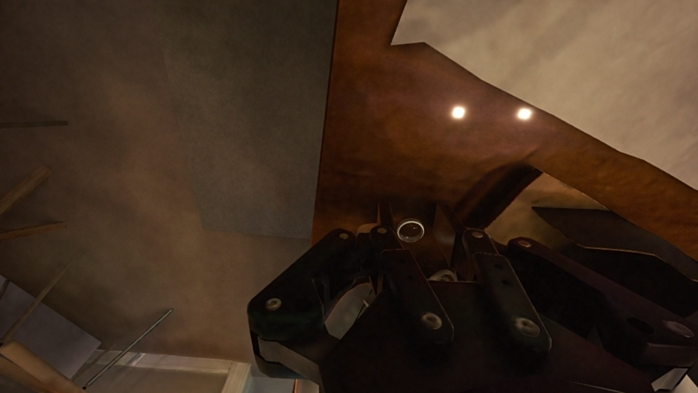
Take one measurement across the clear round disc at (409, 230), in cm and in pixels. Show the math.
Physical size ≈ 1.8 cm
Endpoints: (396, 230), (423, 230)
Size in the image = 423 - 396 = 27 px
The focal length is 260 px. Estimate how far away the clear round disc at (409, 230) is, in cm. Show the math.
Depth = focal length * physical size / size in the image = 260 * 1.8 / 27 = 17.3 cm
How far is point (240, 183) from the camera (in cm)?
104.8
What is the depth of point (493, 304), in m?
0.080
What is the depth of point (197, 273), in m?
1.302
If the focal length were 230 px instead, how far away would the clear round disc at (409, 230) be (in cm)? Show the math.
Depth = focal length * physical size / size in the image = 230 * 1.8 / 27 = 15.3 cm
